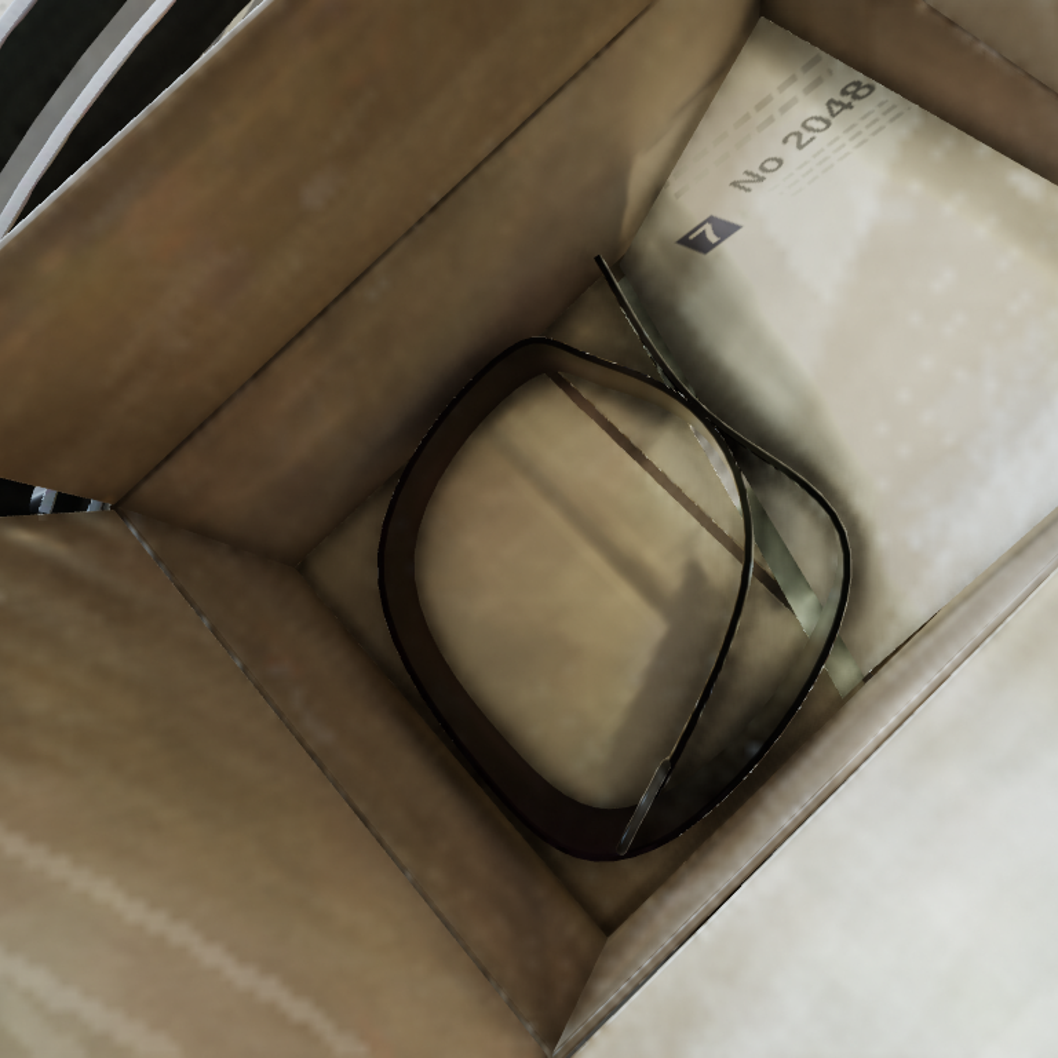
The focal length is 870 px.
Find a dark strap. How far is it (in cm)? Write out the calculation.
Location: (401, 616)
Edges: (443, 411), (762, 758)
Size in pixels = sqrt((762 - 443)^2 + (758 - 411)^2) = 471 px
Physical size: about 19.7 cm
Depth = focal length * physical size / size in pixels = 870 * 19.7 / 471 = 36.4 cm
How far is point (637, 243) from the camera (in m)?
0.399
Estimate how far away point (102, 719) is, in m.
0.224
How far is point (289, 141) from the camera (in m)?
0.220
